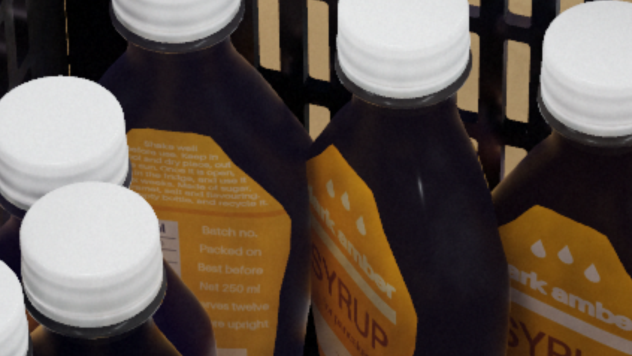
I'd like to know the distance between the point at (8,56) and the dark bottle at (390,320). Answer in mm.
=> 136
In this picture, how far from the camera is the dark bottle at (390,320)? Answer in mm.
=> 1066
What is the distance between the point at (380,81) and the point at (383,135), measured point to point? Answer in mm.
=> 25
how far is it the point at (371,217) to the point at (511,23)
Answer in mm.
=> 69
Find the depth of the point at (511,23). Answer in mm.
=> 1060
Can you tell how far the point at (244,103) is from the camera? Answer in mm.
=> 1068
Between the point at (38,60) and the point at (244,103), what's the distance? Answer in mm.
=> 73
